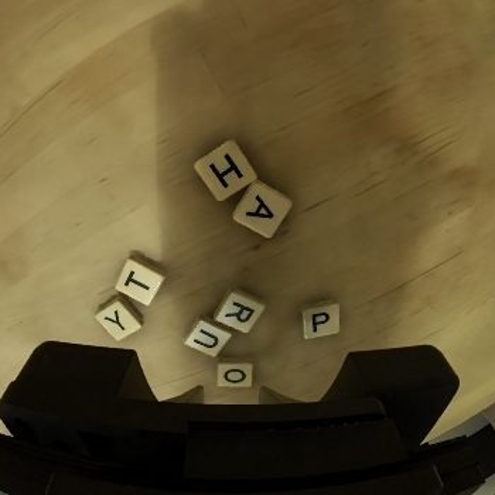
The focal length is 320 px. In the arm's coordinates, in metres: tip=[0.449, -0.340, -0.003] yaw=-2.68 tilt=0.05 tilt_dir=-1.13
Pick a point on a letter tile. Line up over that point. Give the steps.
Letter tile: at (260, 208)
Spot straight below the gripper: (231, 373)
Error right in the image ≈ 0.011 m
Error up in the image ≈ 0.091 m
Image right, in the arm's axes = (cos(yaw), sin(yaw)) = (cos(-2.68), sin(-2.68)) = (-0.895, -0.445)
Image up, in the arm's axes = (-sin(yaw), cos(yaw)) = (0.445, -0.895)
Move = error right × image right + error up × image up = 0.011 × (-0.895, -0.445) + 0.091 × (0.445, -0.895) = (0.031, -0.086) m
Target = tip + move = (0.449, -0.340) + (0.031, -0.086) = (0.480, -0.426) m
Length of the move = √(0.031² + (-0.086)²) = 0.091 m
Lined up to begin with (within 0.02 m)? 0.091 ≥ 0.02, so no
